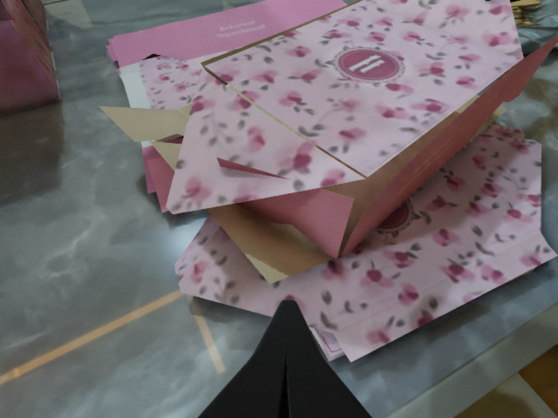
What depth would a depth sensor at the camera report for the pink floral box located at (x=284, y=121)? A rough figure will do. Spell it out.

sixteen centimetres

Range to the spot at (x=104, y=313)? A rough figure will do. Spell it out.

nineteen centimetres

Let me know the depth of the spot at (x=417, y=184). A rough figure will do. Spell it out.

twenty-one centimetres

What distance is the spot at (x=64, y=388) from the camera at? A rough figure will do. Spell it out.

seventeen centimetres

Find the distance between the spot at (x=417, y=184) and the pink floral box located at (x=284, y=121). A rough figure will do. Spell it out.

eleven centimetres

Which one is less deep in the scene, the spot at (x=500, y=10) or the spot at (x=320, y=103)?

the spot at (x=320, y=103)

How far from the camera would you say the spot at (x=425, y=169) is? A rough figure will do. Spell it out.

twenty centimetres

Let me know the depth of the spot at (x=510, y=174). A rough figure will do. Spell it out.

twenty-three centimetres

